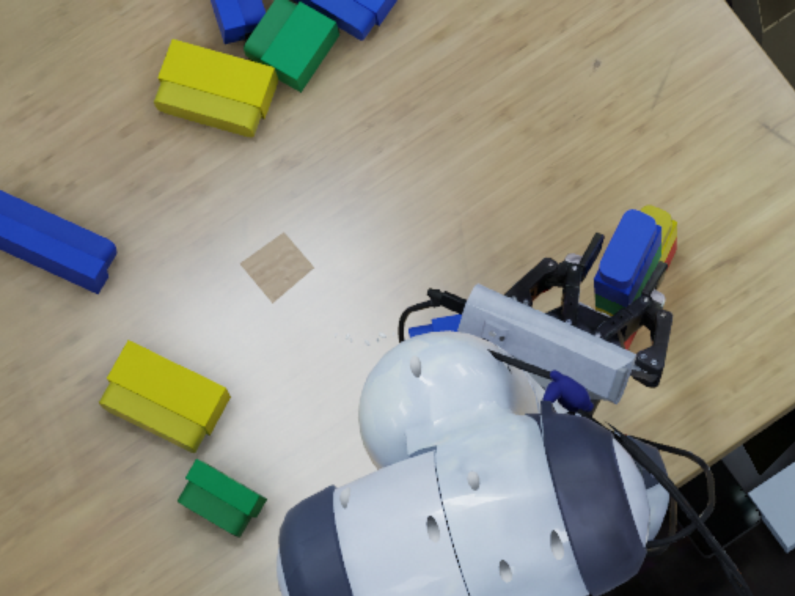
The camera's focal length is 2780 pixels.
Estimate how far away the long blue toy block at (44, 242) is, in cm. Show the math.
True size ≈ 4.8 cm
Edge pixels: (34, 265), (57, 215)
Size in the image = √((57 − 34)² + (265 − 215)²) = 55 px
Distance = focal length × true size ÷ size in the image = 2780 × 4.8 ÷ 55 = 242.6 cm
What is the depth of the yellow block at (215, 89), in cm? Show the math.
True size ≈ 10.0 cm
Edge pixels: (158, 73), (269, 104)
Size in the image = √((269 − 158)² + (104 − 73)²) = 115 px
Distance = focal length × true size ÷ size in the image = 2780 × 10.0 ÷ 115 = 241.7 cm
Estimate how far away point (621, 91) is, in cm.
242.1
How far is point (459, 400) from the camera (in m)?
1.646
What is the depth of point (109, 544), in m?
2.330
